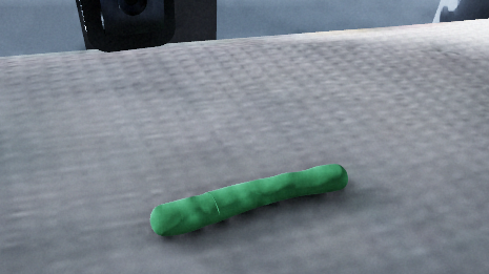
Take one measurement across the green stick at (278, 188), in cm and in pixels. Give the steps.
True span: about 1.1 cm
Edges: (275, 175), (282, 200)
Span in pixels = sqrt((282 - 275)^2 + (200 - 175)^2) = 26 px
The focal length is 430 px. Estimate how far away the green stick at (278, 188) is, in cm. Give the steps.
Distance from the camera = focal length * true span / span in pixels = 430 * 1.1 / 26 = 18.2 cm
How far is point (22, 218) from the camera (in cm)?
17.7
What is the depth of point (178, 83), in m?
0.256
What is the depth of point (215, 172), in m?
0.201
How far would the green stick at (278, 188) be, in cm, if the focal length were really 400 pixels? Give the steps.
Distance from the camera = focal length * true span / span in pixels = 400 * 1.1 / 26 = 16.9 cm
